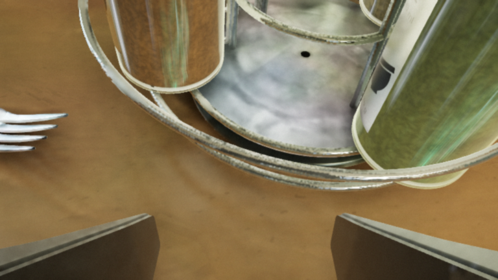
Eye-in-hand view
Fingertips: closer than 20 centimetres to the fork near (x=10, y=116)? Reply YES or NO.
YES
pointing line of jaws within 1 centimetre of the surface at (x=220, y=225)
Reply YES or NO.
NO
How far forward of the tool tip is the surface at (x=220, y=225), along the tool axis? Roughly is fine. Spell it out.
three centimetres
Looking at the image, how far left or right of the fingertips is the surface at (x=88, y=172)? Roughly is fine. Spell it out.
left six centimetres
